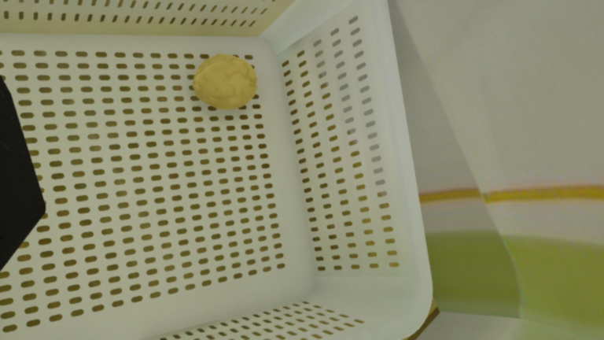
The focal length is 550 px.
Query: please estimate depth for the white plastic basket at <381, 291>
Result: Roughly 0.378m from the viewpoint.
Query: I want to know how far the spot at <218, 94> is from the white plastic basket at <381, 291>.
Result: Just about 0.174m.
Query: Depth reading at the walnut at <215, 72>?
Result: Its depth is about 0.363m.
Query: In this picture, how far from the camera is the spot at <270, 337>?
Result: 0.336m or so.
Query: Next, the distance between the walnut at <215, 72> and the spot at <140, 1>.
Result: The distance is about 0.063m.
